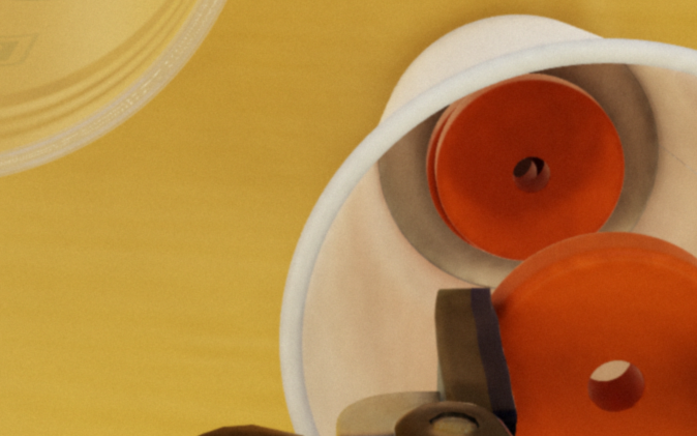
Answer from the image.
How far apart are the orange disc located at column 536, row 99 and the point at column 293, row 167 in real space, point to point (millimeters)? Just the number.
61
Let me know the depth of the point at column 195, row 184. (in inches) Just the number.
11.1
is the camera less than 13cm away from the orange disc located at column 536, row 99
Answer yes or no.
No.
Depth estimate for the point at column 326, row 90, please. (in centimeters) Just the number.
27.5
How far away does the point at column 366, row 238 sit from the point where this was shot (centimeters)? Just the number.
24.5
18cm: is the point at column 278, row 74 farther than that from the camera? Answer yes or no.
Yes.
